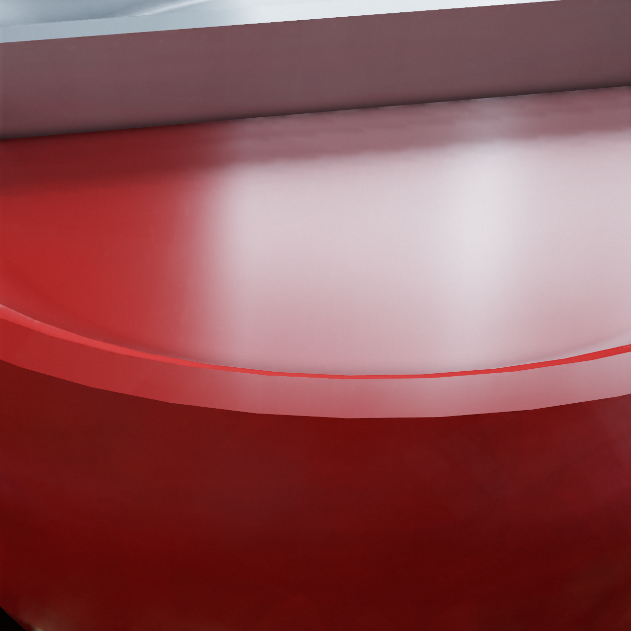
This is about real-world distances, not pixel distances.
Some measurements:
[INFO] measured distance point (325, 163) to point (337, 341): 2 cm.
[INFO] lens-to-point (405, 312) distance: 4 cm.
[INFO] further back: point (520, 589) or point (325, 163): Point (325, 163).
[INFO] point (337, 429) or point (533, 167) farther away: Point (533, 167).
[INFO] depth reading for point (129, 344): 4 cm.
[INFO] point (337, 341) depth: 4 cm.
